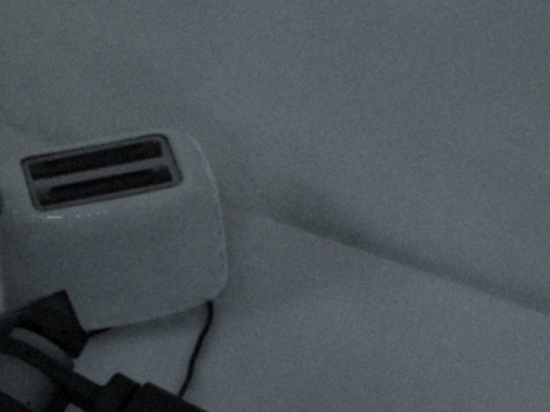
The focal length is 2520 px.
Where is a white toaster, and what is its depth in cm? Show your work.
Pixel: (133, 198)
Endpoints: (83, 141), (121, 324)
Apparent size = sqrt((121 - 83)**2 + (324 - 141)**2) = 187 px
True size ~ 19.3 cm
Depth = focal length * true size / apparent size = 2520 * 19.3 / 187 = 260.1 cm
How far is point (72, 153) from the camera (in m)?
2.58
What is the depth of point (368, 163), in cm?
261.1
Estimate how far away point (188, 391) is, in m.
2.54
